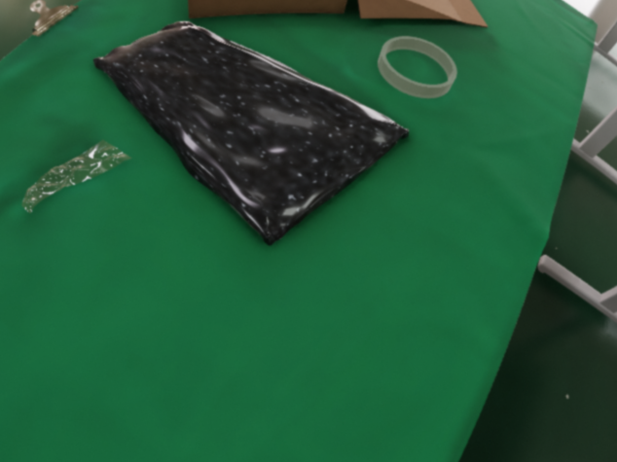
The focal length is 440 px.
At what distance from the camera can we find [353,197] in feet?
1.238

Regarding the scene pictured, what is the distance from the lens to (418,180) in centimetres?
39.6

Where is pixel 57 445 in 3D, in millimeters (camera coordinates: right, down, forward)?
(-182, 145, 254)

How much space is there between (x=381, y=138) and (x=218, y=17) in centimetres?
24.8

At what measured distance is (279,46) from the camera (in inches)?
17.98

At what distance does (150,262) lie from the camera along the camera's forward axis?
327 mm

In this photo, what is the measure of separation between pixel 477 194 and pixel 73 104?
0.404m

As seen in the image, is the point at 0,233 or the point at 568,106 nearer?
the point at 0,233

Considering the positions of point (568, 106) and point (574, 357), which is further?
point (574, 357)

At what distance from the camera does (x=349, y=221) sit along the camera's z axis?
1.201ft

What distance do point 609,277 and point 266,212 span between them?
4.529ft

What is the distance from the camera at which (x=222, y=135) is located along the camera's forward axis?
37.5cm

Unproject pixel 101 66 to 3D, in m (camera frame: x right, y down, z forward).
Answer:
(-0.216, -0.173, 0.408)

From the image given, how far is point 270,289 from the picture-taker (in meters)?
0.330

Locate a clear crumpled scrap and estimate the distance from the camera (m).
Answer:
(44,186), 0.338 m

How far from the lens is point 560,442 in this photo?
0.967 metres

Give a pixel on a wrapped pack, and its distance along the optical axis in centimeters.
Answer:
[283,145], 37.8 centimeters

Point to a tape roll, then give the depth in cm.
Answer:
(449,64), 46.2 cm

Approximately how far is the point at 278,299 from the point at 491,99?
13.41 inches

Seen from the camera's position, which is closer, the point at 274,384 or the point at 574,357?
the point at 274,384
